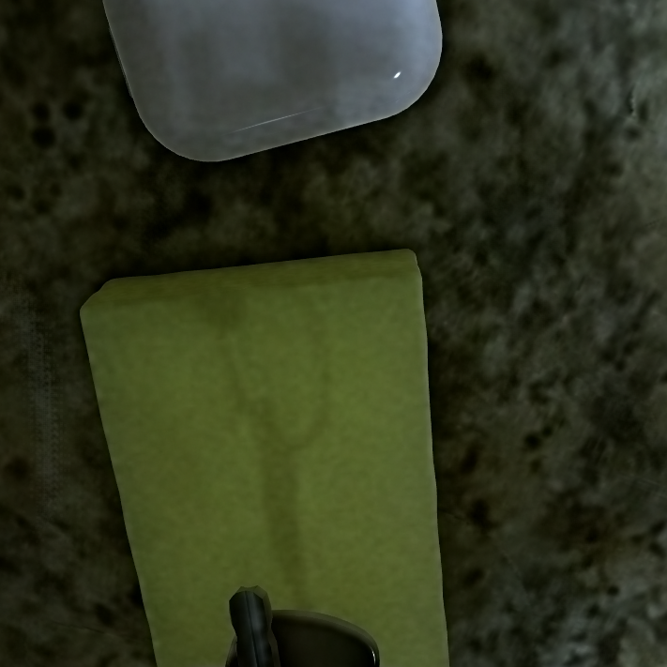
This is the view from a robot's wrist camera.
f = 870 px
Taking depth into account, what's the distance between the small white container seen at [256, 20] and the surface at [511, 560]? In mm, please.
About 137 mm.

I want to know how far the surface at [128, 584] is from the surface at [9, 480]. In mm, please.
About 38 mm.

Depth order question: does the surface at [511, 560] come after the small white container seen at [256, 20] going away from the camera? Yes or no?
Yes.

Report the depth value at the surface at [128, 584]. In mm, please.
About 215 mm.

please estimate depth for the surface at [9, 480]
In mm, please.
About 207 mm.

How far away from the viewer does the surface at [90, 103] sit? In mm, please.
About 181 mm.

